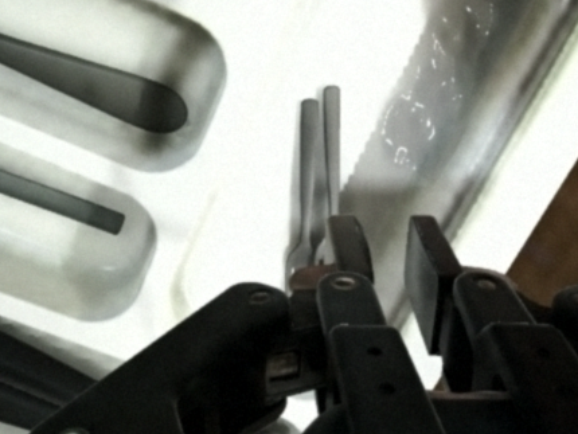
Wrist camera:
Checking: how far is the table knife seen at (x=118, y=89) from my camera right now? Report lengths in centimetres. Digits only.
22.9
What's the depth of the surface at (x=129, y=421) in this frame? Report lengths in centimetres. Digits only.
8.9
What is the distance between the camera and the can opener seen at (x=3, y=367)? Report lengths in centimetres. Digits only.
24.9
Which sits closer to the camera, the surface at (x=550, y=313) or the surface at (x=215, y=66), in this frame?
surface at (x=550, y=313)
